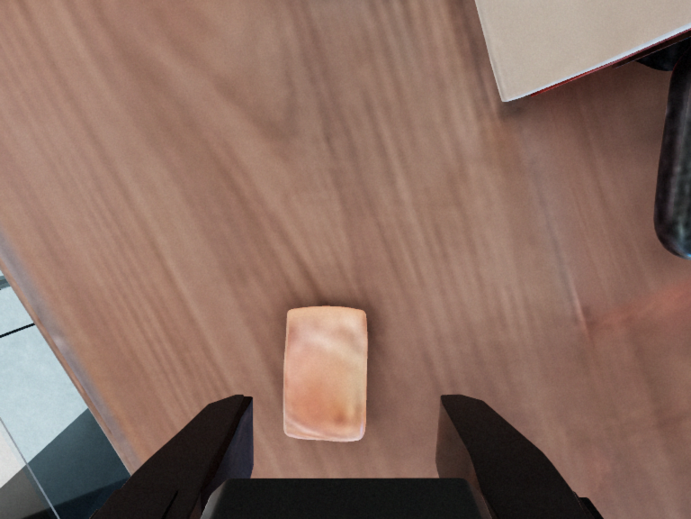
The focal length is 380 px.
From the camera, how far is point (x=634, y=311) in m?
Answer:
0.149 metres
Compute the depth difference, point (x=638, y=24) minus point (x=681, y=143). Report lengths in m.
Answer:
-0.024 metres
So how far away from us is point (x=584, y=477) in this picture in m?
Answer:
0.163 metres
